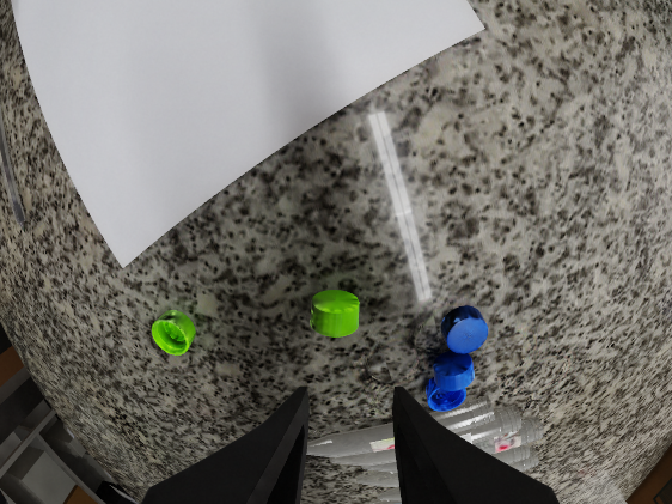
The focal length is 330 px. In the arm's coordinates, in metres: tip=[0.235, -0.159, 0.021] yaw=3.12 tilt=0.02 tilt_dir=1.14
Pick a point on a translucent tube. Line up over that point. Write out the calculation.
Translucent tube: at (359, 441)
Going straight down, the gripper lands at: (351, 334)
Offset right in the image ≈ 0.004 m
Offset up in the image ≈ -0.069 m
Image right, in the arm's axes = (cos(yaw), sin(yaw)) = (cos(3.12), sin(3.12)) = (-1.000, 0.022)
Image up, in the arm's axes = (-sin(yaw), cos(yaw)) = (-0.022, -1.000)
Move = offset right × image right + offset up × image up = 0.004 × (-1.000, 0.022) + (-0.069) × (-0.022, -1.000) = (-0.002, 0.069) m
New position = tip + move = (0.235, -0.159) + (-0.002, 0.069) = (0.233, -0.090) m
Distance to move = √((-0.002)² + 0.069²) = 0.069 m
Lined up to begin with (within 0.02 m)? 0.069 ≥ 0.02, so no
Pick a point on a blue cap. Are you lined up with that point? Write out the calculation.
Blue cap: at (462, 326)
Going straight down, the gripper lands at: (351, 334)
Offset right in the image ≈ 0.050 m
Offset up in the image ≈ 0.009 m
Image right, in the arm's axes = (cos(yaw), sin(yaw)) = (cos(3.12), sin(3.12)) = (-1.000, 0.022)
Image up, in the arm's axes = (-sin(yaw), cos(yaw)) = (-0.022, -1.000)
Move = offset right × image right + offset up × image up = 0.050 × (-1.000, 0.022) + 0.009 × (-0.022, -1.000) = (-0.050, -0.008) m
New position = tip + move = (0.235, -0.159) + (-0.050, -0.008) = (0.185, -0.167) m
Distance to move = √((-0.050)² + (-0.008)²) = 0.051 m
Lined up (within 0.02 m)? 0.051 ≥ 0.02, so no
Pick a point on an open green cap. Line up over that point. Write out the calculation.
Open green cap: at (177, 332)
Going straight down, the gripper lands at: (351, 334)
Offset right in the image ≈ -0.094 m
Offset up in the image ≈ -0.006 m
Image right, in the arm's axes = (cos(yaw), sin(yaw)) = (cos(3.12), sin(3.12)) = (-1.000, 0.022)
Image up, in the arm's axes = (-sin(yaw), cos(yaw)) = (-0.022, -1.000)
Move = offset right × image right + offset up × image up = -0.094 × (-1.000, 0.022) + (-0.006) × (-0.022, -1.000) = (0.094, 0.004) m
New position = tip + move = (0.235, -0.159) + (0.094, 0.004) = (0.329, -0.155) m
Distance to move = √(0.094² + 0.004²) = 0.094 m
Lined up to begin with (within 0.02 m)? 0.094 ≥ 0.02, so no
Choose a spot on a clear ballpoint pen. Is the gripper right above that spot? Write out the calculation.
Clear ballpoint pen: at (11, 194)
Going straight down, the gripper lands at: (351, 334)
Offset right in the image ≈ -0.216 m
Offset up in the image ≈ 0.072 m
Image right, in the arm's axes = (cos(yaw), sin(yaw)) = (cos(3.12), sin(3.12)) = (-1.000, 0.022)
Image up, in the arm's axes = (-sin(yaw), cos(yaw)) = (-0.022, -1.000)
Move = offset right × image right + offset up × image up = -0.216 × (-1.000, 0.022) + 0.072 × (-0.022, -1.000) = (0.214, -0.077) m
New position = tip + move = (0.235, -0.159) + (0.214, -0.077) = (0.449, -0.236) m
Distance to move = √(0.214² + (-0.077)²) = 0.227 m
Lined up (within 0.02 m)? 0.227 ≥ 0.02, so no
